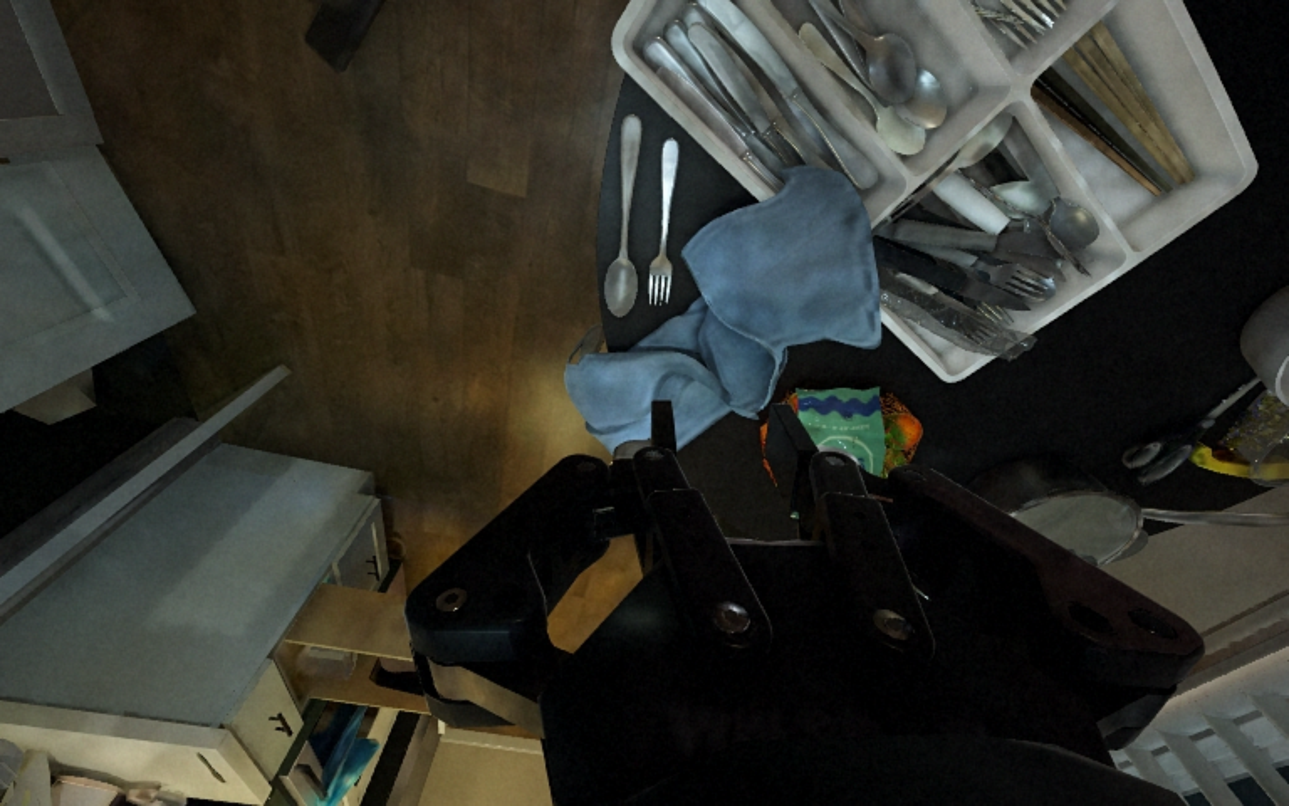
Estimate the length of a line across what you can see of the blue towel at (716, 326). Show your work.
Physical size ≈ 39.1 cm
Edges: (577, 410), (870, 234)
Size in pixels = √((870 - 577)² + (410 - 234)²) = 342 px
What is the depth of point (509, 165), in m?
1.12
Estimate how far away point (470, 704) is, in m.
0.08
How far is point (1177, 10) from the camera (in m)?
0.34
